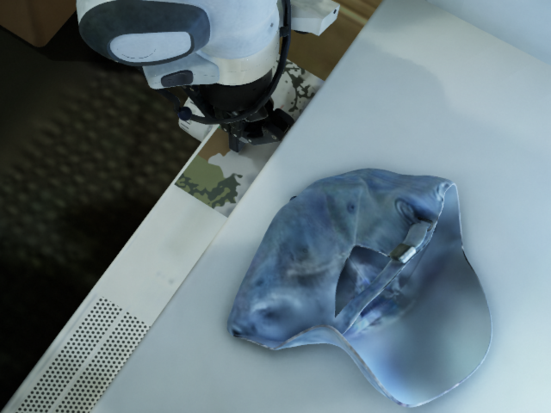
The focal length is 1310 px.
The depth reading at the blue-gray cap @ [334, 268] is 3.8 feet.
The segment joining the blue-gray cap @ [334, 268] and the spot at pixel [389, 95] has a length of 0.7 feet.
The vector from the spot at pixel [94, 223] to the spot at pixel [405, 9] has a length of 2.9 feet.
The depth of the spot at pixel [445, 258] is 3.9 feet.
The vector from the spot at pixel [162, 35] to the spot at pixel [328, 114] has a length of 0.7 feet.
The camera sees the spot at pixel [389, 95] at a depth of 4.1 feet.
